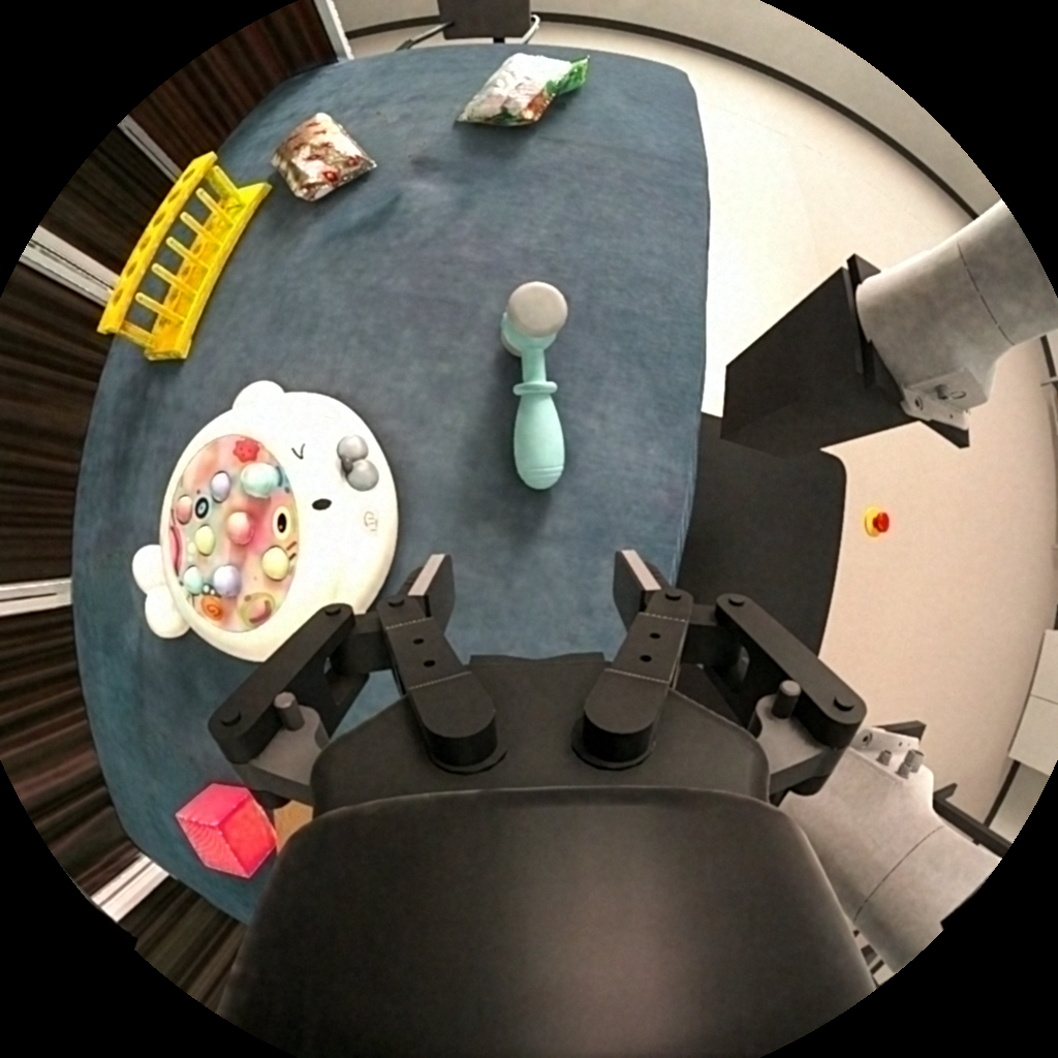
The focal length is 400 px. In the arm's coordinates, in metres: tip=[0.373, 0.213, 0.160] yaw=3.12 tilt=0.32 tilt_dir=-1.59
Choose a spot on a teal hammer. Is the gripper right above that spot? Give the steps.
Teal hammer: at (532, 452)
Where the gripper would land: (532, 557)
Error right in the picture ≈ 0.002 m
Error up in the picture ≈ 0.065 m
Picture right, in the arm's axes = (cos(yaw), sin(yaw)) = (cos(3.12), sin(3.12)) = (-1.000, 0.022)
Picture up, in the arm's axes = (-sin(yaw), cos(yaw)) = (-0.022, -1.000)
Move = error right × picture right + error up × picture up = 0.002 × (-1.000, 0.022) + 0.065 × (-0.022, -1.000) = (-0.003, -0.065) m
New position = tip + move = (0.373, 0.213) + (-0.003, -0.065) = (0.370, 0.148) m
Length of the move = √((-0.003)² + (-0.065)²) = 0.065 m
Lined up (within 0.02 m)? 0.065 ≥ 0.02, so no
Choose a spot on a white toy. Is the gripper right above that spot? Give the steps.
White toy: at (223, 562)
Where the gripper would land: (532, 557)
Error right in the picture ≈ -0.218 m
Error up in the picture ≈ 0.001 m
Picture right, in the arm's axes = (cos(yaw), sin(yaw)) = (cos(3.12), sin(3.12)) = (-1.000, 0.022)
Picture up, in the arm's axes = (-sin(yaw), cos(yaw)) = (-0.022, -1.000)
Move = error right × picture right + error up × picture up = -0.218 × (-1.000, 0.022) + 0.001 × (-0.022, -1.000) = (0.218, -0.006) m
New position = tip + move = (0.373, 0.213) + (0.218, -0.006) = (0.591, 0.207) m
Length of the move = √(0.218² + (-0.006)²) = 0.218 m
Lined up (within 0.02 m)? 0.218 ≥ 0.02, so no
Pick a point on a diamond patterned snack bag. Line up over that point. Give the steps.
Diamond patterned snack bag: at (314, 167)
Where the gripper would land: (532, 557)
Error right in the picture ≈ -0.203 m
Error up in the picture ≈ 0.380 m
Picture right, in the arm's axes = (cos(yaw), sin(yaw)) = (cos(3.12), sin(3.12)) = (-1.000, 0.022)
Picture up, in the arm's axes = (-sin(yaw), cos(yaw)) = (-0.022, -1.000)
Move = error right × picture right + error up × picture up = -0.203 × (-1.000, 0.022) + 0.380 × (-0.022, -1.000) = (0.195, -0.384) m
New position = tip + move = (0.373, 0.213) + (0.195, -0.384) = (0.568, -0.171) m
Length of the move = √(0.195² + (-0.384)²) = 0.431 m
Lined up to begin with (within 0.02 m)? 0.431 ≥ 0.02, so no
